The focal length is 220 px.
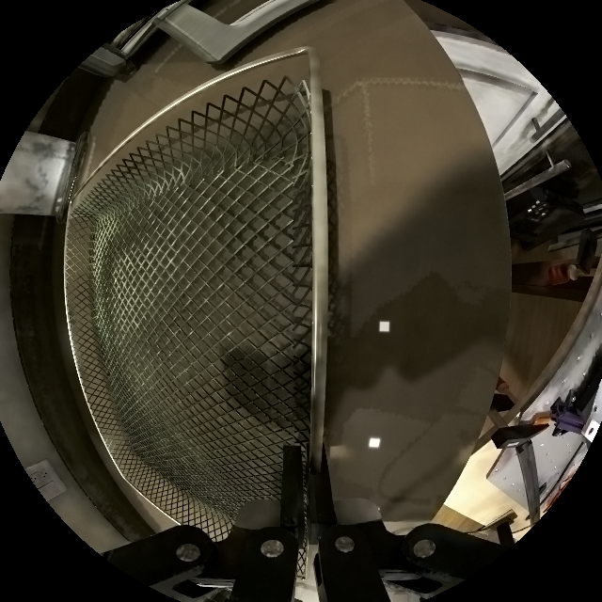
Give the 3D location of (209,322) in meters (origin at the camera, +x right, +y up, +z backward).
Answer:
(-0.044, -0.010, -0.101)

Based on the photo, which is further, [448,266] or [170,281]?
[170,281]

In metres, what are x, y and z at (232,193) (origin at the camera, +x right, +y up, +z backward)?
(-0.031, 0.049, -0.090)

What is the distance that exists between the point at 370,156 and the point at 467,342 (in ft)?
0.263

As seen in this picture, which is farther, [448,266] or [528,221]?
[528,221]

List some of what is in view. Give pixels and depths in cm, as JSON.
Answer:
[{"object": "frying basket", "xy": [314, 71], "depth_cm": 4.1}]

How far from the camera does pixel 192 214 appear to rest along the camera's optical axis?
0.099m

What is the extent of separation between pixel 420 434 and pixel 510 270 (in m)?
0.077

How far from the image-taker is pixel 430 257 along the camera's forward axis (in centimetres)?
6.9

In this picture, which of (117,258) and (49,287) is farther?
(49,287)

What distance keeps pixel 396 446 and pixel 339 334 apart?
2.36 inches

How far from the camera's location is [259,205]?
87 mm

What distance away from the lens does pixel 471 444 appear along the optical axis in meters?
0.067

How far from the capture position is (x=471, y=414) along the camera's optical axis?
0.220ft

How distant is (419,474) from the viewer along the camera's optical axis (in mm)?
76

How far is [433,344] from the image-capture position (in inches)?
2.81

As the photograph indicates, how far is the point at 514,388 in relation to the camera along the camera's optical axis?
733mm

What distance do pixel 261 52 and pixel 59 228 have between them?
42.4 cm
